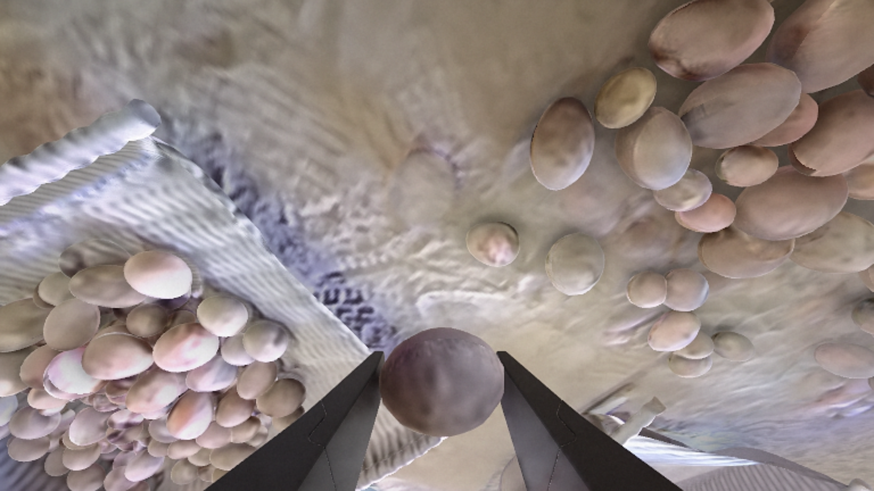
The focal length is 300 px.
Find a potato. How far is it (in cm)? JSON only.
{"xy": [751, 89], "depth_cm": 15.5}
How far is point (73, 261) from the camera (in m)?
0.241
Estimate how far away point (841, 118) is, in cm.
17.2
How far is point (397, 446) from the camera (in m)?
0.326
